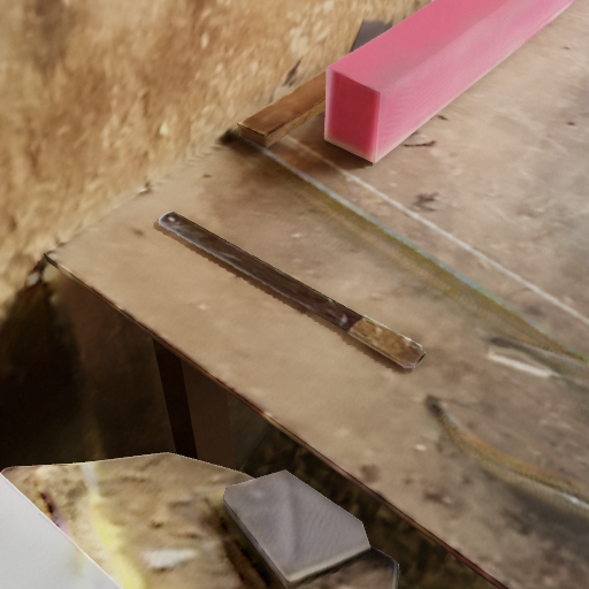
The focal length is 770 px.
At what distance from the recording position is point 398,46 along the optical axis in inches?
32.81

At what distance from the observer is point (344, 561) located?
529 millimetres

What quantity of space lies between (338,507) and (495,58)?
643 mm

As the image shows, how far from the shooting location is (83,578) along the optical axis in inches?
20.39

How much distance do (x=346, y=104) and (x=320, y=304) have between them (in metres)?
0.246

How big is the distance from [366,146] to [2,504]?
50.1 centimetres

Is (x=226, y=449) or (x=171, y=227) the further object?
(x=226, y=449)

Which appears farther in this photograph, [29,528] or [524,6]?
[524,6]

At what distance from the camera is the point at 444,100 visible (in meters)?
0.899

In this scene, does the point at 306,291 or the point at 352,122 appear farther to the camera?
the point at 352,122

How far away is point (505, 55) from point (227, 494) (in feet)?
2.272

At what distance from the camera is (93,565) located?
524mm

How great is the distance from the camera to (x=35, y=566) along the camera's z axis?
527 millimetres

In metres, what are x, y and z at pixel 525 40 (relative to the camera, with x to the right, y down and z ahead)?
(0.304, -0.334, 1.014)

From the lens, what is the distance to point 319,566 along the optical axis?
0.522 m

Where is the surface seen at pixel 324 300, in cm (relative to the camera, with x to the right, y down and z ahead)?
(2.7, 0.6, 68.5)

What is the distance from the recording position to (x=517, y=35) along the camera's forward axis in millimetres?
982
